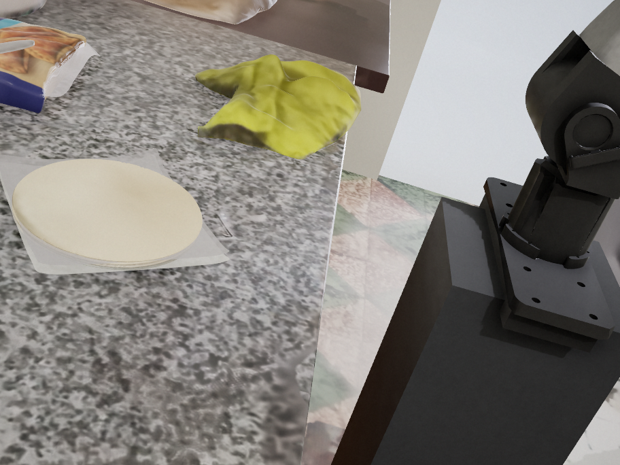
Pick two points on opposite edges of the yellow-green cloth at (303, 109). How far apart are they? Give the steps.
True size ≈ 13.7 cm
Edges: (210, 89), (354, 121)
Size in the image = √((354 - 210)² + (121 - 89)²) = 148 px
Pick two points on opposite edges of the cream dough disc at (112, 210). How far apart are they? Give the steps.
True size ≈ 11.9 cm
Edges: (12, 196), (202, 223)
Size in the image = √((202 - 12)² + (223 - 196)²) = 192 px
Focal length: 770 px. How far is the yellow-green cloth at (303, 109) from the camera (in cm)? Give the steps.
Distance from the camera = focal length × true size / size in the image = 770 × 13.7 / 148 = 71.3 cm
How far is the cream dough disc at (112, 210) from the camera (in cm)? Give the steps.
Distance from the camera = focal length × true size / size in the image = 770 × 11.9 / 192 = 47.7 cm
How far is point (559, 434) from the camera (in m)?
0.594
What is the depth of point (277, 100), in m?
0.681
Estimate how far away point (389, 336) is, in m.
0.710
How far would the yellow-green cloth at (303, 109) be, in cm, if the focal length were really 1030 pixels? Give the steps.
Distance from the camera = focal length × true size / size in the image = 1030 × 13.7 / 148 = 95.3 cm
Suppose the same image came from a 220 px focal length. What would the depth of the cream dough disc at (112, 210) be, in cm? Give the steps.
Distance from the camera = focal length × true size / size in the image = 220 × 11.9 / 192 = 13.6 cm
